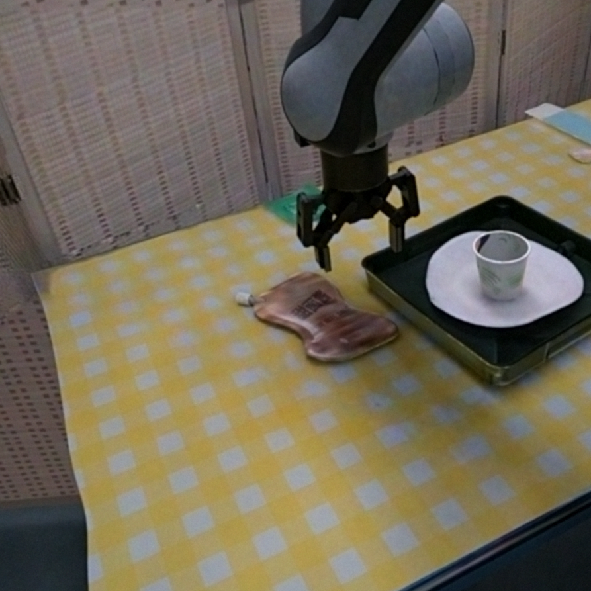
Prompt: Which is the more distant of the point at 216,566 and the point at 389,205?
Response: The point at 389,205.

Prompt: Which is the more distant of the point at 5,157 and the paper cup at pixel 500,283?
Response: The point at 5,157.

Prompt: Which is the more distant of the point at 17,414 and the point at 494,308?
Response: The point at 17,414.

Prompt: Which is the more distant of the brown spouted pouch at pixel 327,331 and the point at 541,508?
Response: The brown spouted pouch at pixel 327,331.

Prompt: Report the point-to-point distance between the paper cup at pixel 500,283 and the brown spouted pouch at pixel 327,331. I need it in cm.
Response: 22.7 cm.

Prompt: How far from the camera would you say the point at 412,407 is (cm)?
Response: 73.3 cm.

